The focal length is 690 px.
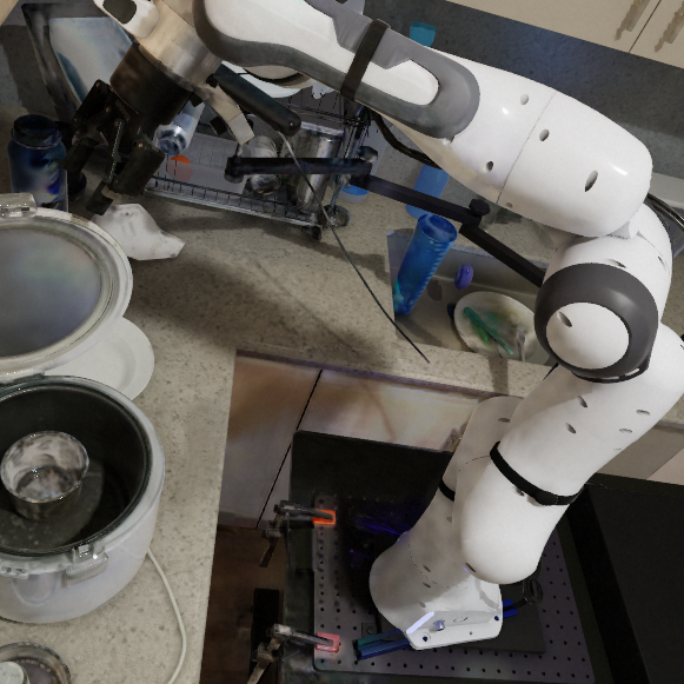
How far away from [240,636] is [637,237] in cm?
161.5

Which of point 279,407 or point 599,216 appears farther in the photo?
point 279,407

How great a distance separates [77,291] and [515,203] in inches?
21.47

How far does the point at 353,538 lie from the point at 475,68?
82.7 cm

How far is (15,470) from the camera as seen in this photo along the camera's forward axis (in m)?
0.93

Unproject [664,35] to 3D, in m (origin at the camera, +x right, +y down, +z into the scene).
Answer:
(0.570, -0.541, 1.228)

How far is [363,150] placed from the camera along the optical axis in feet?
3.67

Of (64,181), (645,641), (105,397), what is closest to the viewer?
(105,397)

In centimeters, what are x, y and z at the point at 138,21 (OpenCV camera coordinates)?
(-19.8, -31.2, 66.8)

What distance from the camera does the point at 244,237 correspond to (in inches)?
60.28

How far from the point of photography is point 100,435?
3.187ft

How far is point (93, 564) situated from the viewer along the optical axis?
0.78 meters

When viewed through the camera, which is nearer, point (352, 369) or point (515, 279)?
point (352, 369)

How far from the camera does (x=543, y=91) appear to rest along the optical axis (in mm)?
595

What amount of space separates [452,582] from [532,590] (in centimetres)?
27.7

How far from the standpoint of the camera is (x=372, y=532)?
46.83 inches

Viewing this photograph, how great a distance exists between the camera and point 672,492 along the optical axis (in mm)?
1457
